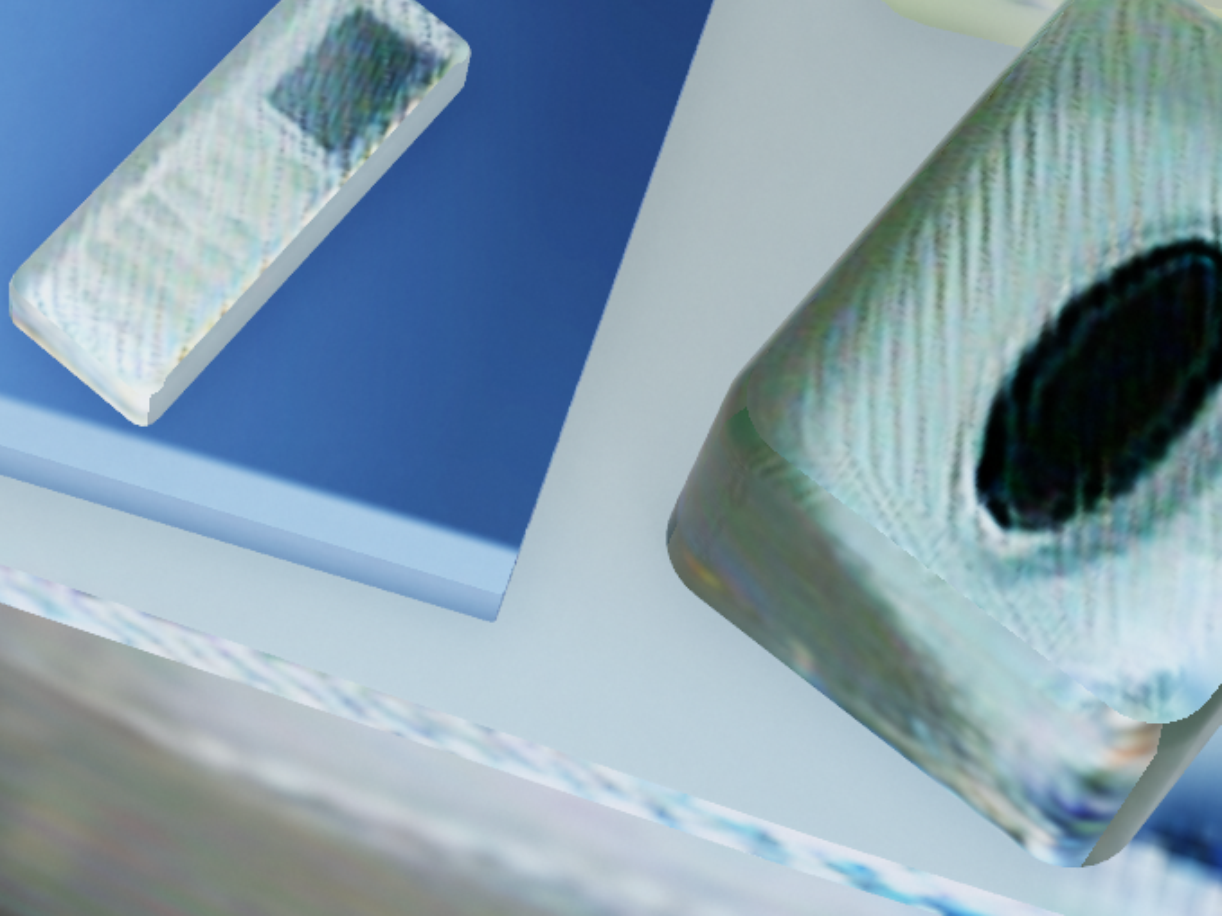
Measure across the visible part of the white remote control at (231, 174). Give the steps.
Physical size ≈ 4.5 cm
Opposite edges: (167, 115), (313, 249)
Size in pixels = √((313 − 167)² + (249 − 115)²) = 198 px
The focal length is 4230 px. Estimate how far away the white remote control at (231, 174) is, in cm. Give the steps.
Distance from the camera = focal length × physical size ÷ size in pixels = 4230 × 4.5 ÷ 198 = 96.1 cm
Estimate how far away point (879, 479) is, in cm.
88.0
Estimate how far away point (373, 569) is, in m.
0.948
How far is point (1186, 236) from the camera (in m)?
0.907
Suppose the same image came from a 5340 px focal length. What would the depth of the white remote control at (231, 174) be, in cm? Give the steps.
Distance from the camera = focal length × physical size ÷ size in pixels = 5340 × 4.5 ÷ 198 = 121.4 cm
